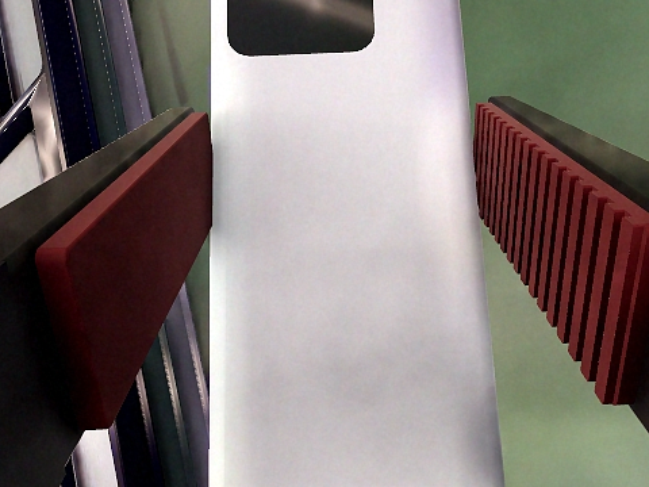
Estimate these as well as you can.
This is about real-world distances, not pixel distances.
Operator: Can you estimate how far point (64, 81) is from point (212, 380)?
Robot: 24.6 cm.
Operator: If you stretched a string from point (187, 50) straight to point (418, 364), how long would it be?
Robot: 24.7 cm.
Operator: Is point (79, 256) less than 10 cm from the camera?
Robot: Yes.
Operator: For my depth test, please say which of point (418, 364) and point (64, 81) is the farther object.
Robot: Point (64, 81).
